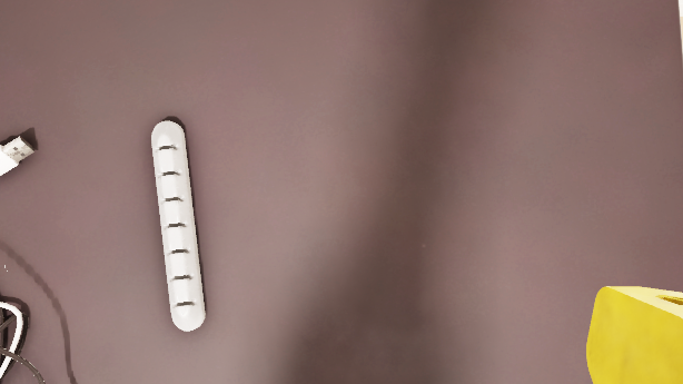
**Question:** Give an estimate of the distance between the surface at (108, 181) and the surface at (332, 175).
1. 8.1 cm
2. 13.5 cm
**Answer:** 2

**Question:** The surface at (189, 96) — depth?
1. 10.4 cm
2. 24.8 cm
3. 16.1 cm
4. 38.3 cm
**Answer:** 4

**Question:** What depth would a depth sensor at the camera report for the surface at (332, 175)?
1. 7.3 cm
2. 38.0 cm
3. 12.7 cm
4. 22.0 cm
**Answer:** 2

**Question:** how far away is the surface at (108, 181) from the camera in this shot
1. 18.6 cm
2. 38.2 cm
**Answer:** 2

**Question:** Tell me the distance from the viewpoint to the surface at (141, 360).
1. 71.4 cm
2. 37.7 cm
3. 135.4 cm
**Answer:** 2

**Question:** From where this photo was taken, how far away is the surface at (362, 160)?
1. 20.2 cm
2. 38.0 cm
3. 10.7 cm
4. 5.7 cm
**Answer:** 2

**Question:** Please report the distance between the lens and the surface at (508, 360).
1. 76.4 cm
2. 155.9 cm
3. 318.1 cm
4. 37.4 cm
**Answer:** 4

